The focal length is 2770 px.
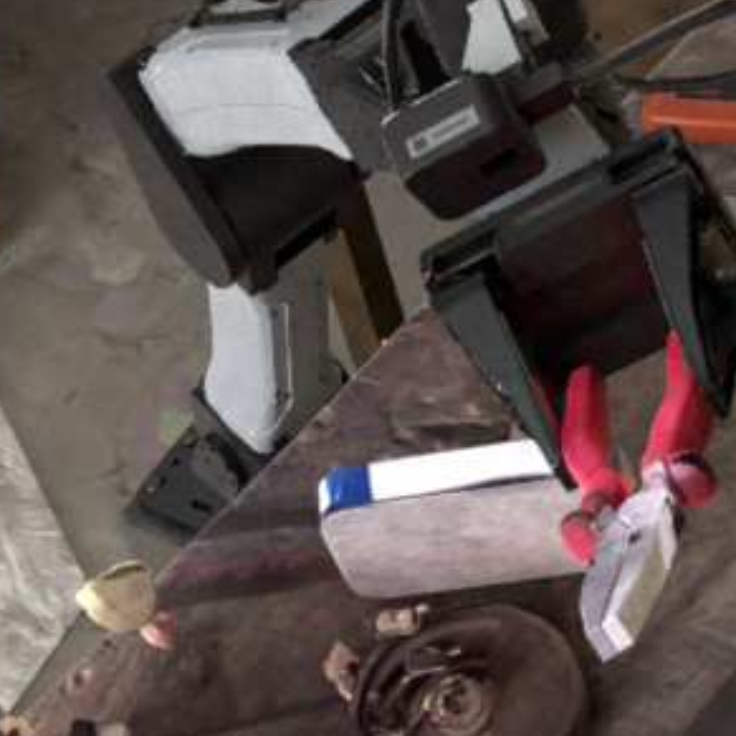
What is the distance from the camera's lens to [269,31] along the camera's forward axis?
1.156 meters

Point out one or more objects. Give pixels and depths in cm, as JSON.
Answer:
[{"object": "red handled pliers", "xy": [633, 532], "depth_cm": 80.0}]

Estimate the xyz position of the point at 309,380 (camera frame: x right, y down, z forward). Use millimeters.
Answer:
(-31, 7, 1471)

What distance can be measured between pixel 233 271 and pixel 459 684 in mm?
276

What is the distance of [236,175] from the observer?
4.217ft

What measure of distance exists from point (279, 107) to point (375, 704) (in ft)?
0.822

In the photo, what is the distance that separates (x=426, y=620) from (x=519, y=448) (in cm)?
9.1

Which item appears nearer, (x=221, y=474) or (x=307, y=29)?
(x=307, y=29)

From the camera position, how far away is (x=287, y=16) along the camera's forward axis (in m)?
1.161

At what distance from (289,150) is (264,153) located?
0.040 feet

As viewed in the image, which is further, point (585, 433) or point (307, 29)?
point (307, 29)

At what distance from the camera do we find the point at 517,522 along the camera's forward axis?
3.650 ft

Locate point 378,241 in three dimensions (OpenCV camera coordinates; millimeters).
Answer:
(8, -98, 2140)

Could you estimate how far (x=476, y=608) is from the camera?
113.4 cm

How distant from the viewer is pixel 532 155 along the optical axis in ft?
2.953

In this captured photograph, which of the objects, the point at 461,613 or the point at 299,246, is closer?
the point at 461,613

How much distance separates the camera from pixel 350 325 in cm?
219.4

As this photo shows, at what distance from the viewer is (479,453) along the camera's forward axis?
1.094 metres
